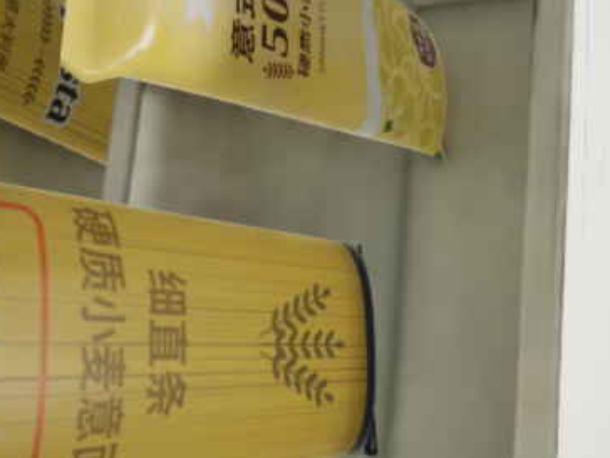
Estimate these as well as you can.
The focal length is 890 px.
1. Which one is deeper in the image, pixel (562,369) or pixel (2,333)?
Pixel (562,369).
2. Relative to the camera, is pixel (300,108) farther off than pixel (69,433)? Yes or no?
Yes.
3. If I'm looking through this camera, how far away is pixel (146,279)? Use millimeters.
206 millimeters.
